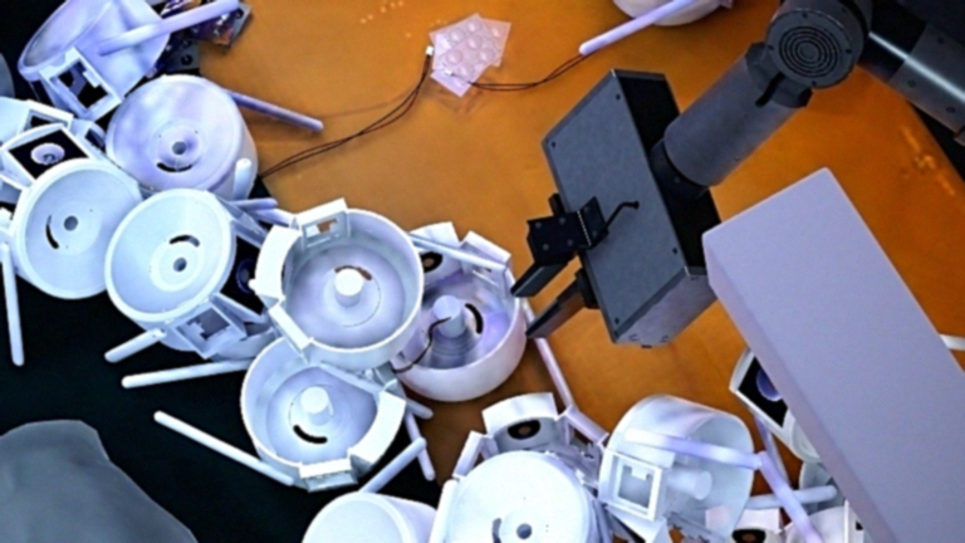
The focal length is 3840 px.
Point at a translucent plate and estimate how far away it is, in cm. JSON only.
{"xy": [468, 59], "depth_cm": 265.4}
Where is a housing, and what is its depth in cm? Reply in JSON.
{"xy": [169, 272], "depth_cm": 254.9}
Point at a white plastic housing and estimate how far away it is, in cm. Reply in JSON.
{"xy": [664, 11], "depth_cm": 262.8}
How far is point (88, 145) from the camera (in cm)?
258.4
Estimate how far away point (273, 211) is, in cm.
259.4
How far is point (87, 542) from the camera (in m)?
2.44
